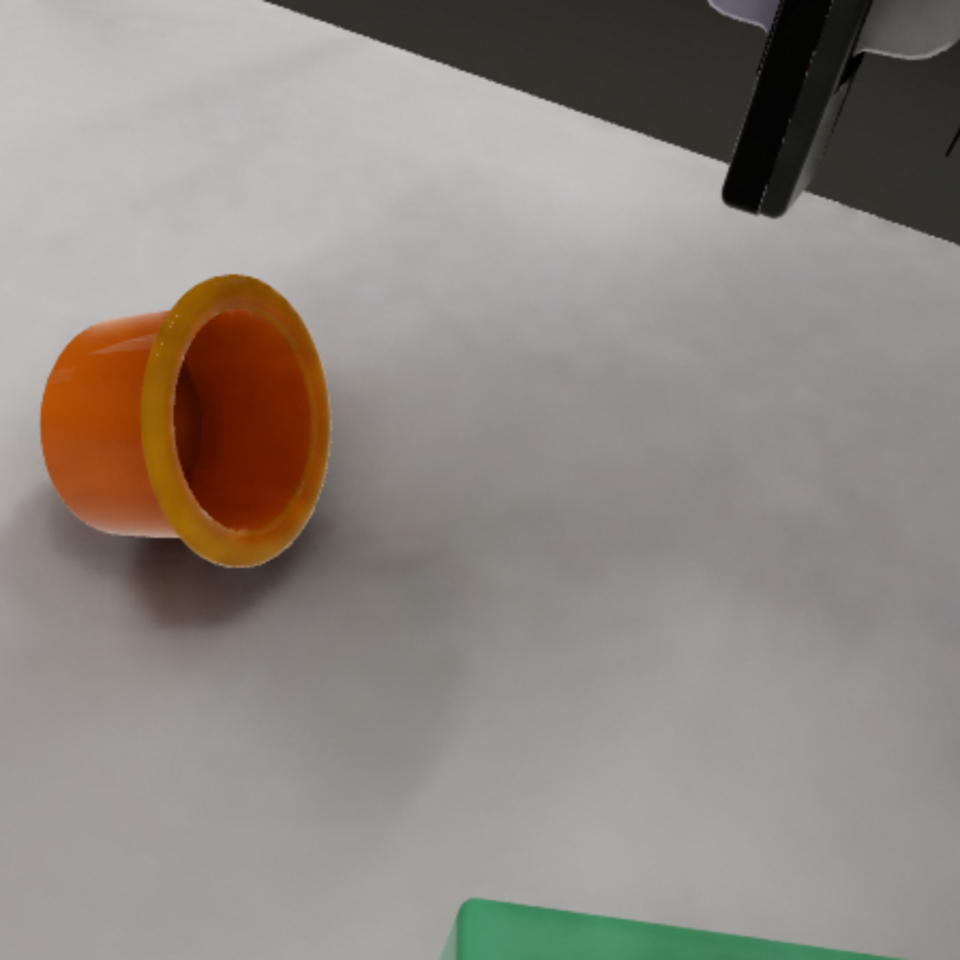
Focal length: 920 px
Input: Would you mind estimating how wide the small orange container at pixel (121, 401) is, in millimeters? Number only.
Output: 53
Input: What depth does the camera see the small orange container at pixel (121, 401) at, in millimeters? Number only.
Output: 149
